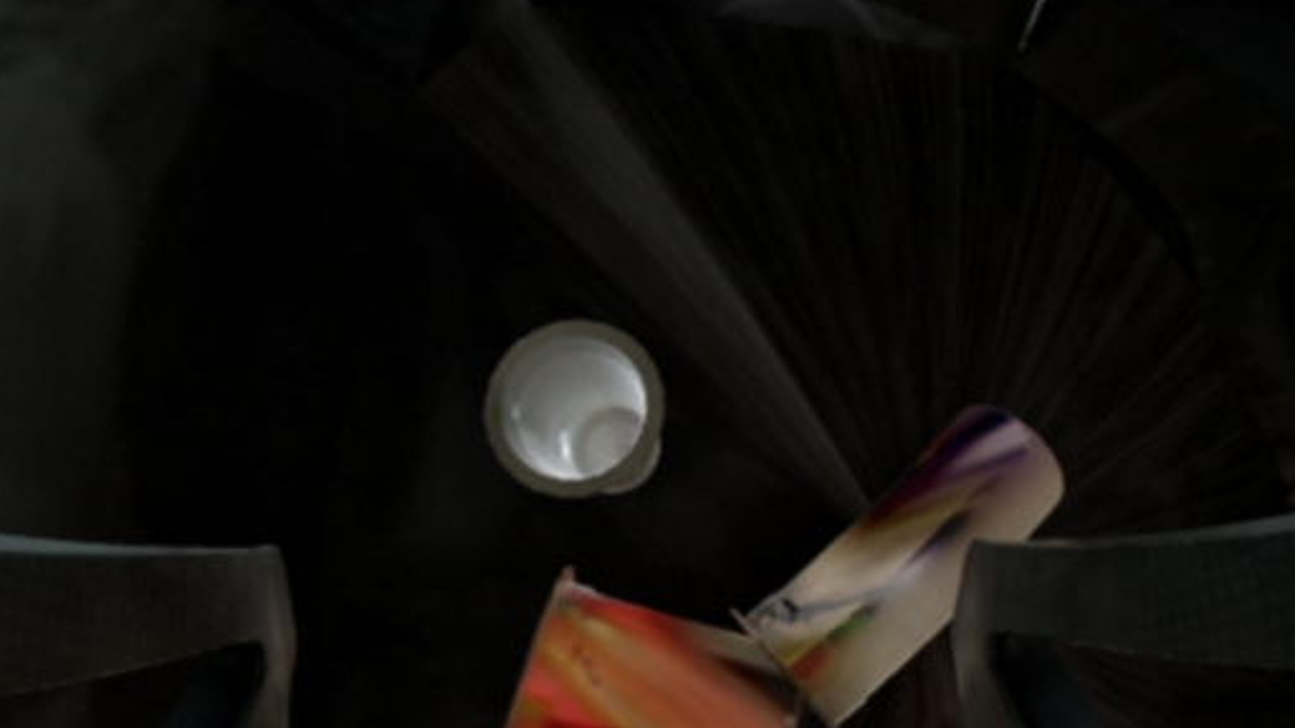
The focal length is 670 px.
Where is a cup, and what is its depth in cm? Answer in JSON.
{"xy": [570, 420], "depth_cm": 18.6}
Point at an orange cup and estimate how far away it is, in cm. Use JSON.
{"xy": [600, 709], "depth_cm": 12.1}
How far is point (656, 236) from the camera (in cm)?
21.9
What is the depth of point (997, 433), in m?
0.143
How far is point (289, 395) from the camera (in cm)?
18.5
